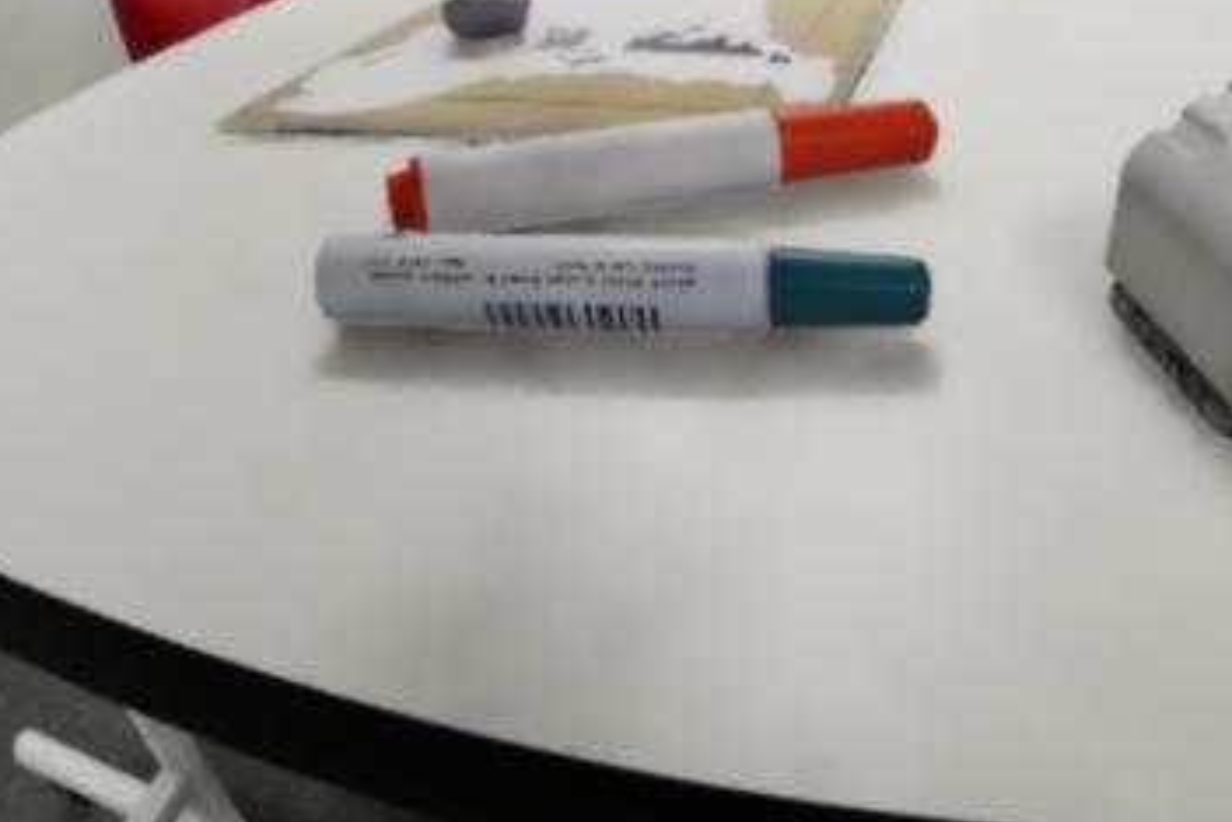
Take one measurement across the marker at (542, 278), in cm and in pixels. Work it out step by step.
Physical span: about 1.8 cm
Opposite edges: (541, 328), (543, 234)
Span in pixels = sqrt((543 - 541)^2 + (328 - 234)^2) = 94 px
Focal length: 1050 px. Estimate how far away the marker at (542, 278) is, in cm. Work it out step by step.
Distance = focal length * physical span / span in pixels = 1050 * 1.8 / 94 = 20.1 cm
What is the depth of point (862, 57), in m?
0.358
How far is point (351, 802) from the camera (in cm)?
86.4
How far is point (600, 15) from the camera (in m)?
0.419
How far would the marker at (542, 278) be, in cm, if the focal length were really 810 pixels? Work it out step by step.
Distance = focal length * physical span / span in pixels = 810 * 1.8 / 94 = 15.5 cm
